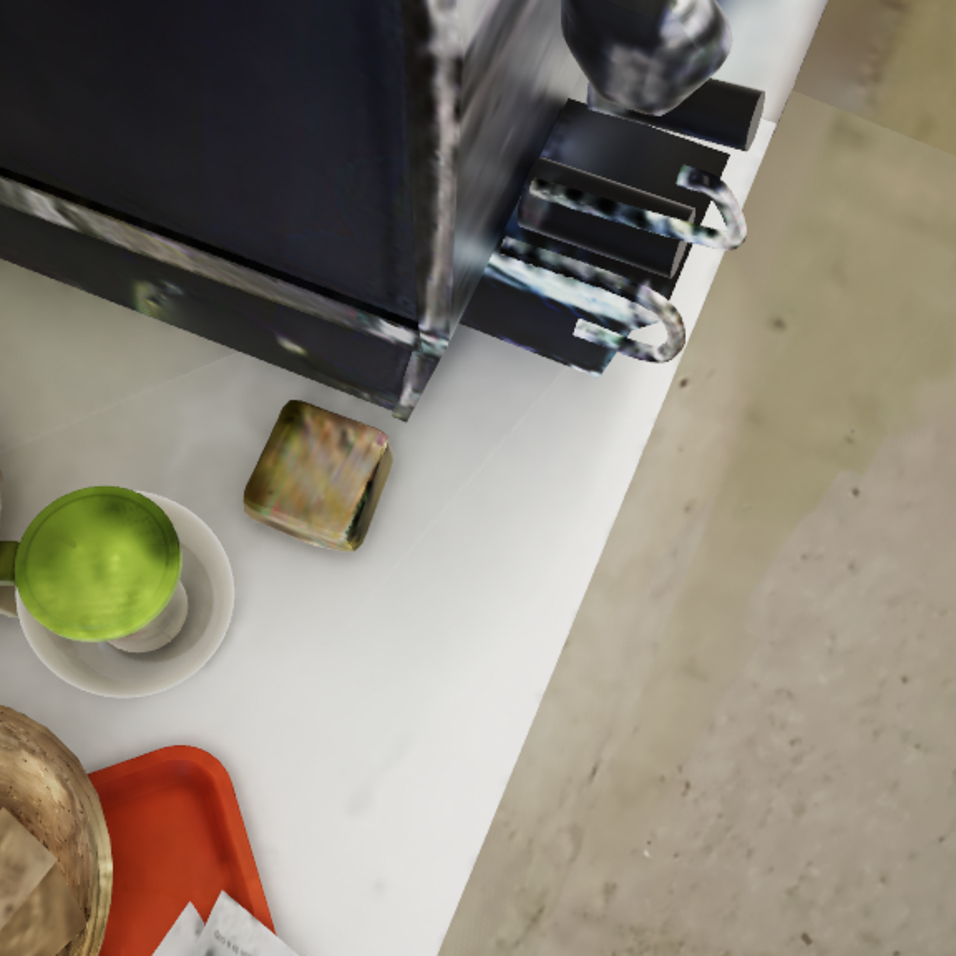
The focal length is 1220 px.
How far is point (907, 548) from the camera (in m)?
1.786
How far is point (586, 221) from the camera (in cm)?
66.3
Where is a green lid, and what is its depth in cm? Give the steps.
Position in the image: (77, 551)
Endpoints: (14, 564), (182, 564)
Span in pixels = 182 - 14 = 168 px
True span: about 8.5 cm
Depth = focal length * true span / span in pixels = 1220 * 8.5 / 168 = 61.7 cm
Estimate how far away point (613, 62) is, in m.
0.495
